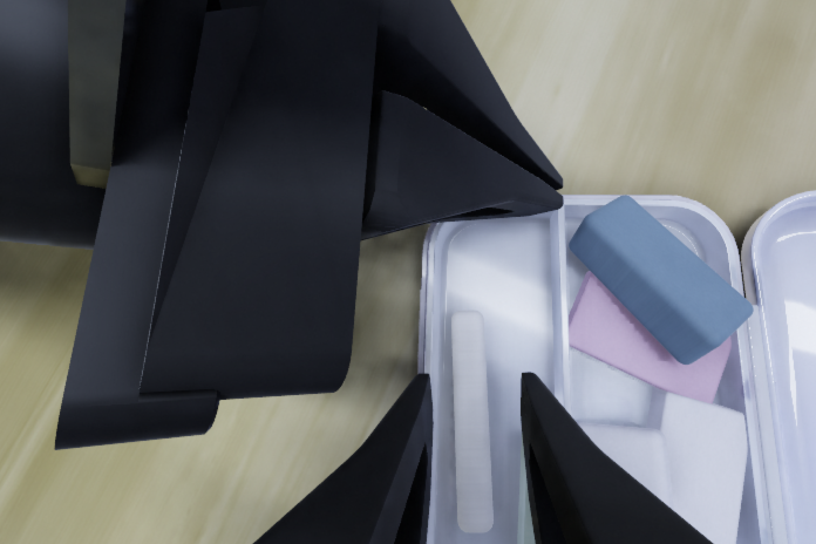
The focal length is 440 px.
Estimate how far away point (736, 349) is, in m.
0.121
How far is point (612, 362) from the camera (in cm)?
12.4
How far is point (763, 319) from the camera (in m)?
0.123
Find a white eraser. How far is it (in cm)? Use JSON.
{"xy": [477, 440], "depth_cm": 10.9}
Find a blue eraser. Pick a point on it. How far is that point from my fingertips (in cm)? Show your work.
Where the fingertips would meet: pixel (475, 393), depth ≈ 10.6 cm
Blue eraser: pixel (650, 273), depth ≈ 11.2 cm
Forward = object depth − fingertip depth = 11.2 − 10.6 = 0.6 cm
Right of the fingertips ≈ 4.4 cm
Down from the fingertips ≈ -2.8 cm
Total distance = √(forward² + right² + down²) = √(0.6² + 4.4² + (-2.8)²) = 5.2 cm
